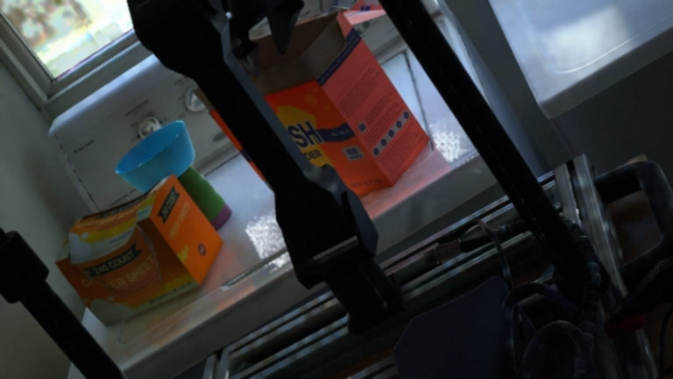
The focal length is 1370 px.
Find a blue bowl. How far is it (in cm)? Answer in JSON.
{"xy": [151, 166], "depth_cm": 193.6}
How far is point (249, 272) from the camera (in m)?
1.83
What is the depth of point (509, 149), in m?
1.17
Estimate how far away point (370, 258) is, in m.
1.42
